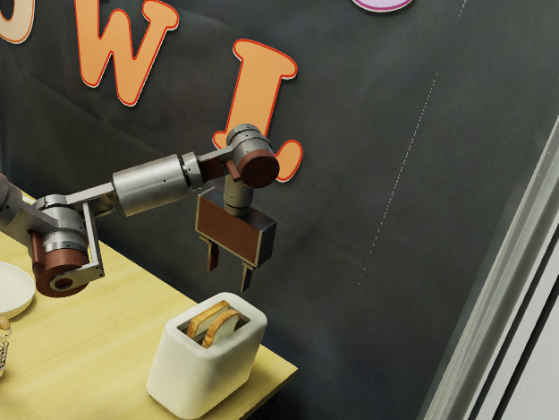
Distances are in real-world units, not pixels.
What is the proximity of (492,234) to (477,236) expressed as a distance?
3.1 cm

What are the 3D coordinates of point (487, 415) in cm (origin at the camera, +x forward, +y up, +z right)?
(162.0, -50.1, 51.0)

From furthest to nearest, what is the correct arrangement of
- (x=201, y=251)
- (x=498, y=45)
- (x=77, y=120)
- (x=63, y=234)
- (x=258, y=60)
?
(x=77, y=120) > (x=201, y=251) > (x=258, y=60) > (x=498, y=45) > (x=63, y=234)

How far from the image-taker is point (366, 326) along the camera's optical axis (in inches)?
58.16

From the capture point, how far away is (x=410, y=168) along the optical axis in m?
1.335

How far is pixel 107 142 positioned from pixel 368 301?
0.817m

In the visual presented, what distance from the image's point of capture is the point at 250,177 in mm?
1043

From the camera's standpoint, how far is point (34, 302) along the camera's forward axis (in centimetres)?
149.9

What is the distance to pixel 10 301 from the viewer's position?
1468mm

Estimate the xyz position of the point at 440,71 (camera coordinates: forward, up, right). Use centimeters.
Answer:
(126.5, 27.4, 31.8)

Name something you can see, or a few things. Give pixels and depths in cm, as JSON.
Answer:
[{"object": "white toaster", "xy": [182, 382], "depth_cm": 126.4}, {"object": "bread slice", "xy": [225, 325], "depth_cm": 127.7}]

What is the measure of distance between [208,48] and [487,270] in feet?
2.741

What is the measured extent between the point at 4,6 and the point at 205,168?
3.885 feet

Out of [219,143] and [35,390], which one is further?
[219,143]

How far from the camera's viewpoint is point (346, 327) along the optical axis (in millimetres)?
1511

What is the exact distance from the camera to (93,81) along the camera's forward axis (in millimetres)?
1719

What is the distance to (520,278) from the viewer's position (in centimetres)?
114.1

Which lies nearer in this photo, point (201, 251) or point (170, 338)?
point (170, 338)
